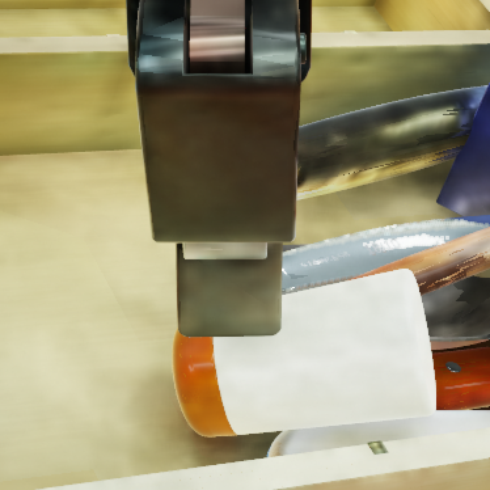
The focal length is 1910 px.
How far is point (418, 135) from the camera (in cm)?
51.4
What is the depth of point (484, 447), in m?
0.416
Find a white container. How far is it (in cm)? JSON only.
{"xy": [219, 385], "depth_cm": 42.5}
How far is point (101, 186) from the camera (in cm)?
50.6
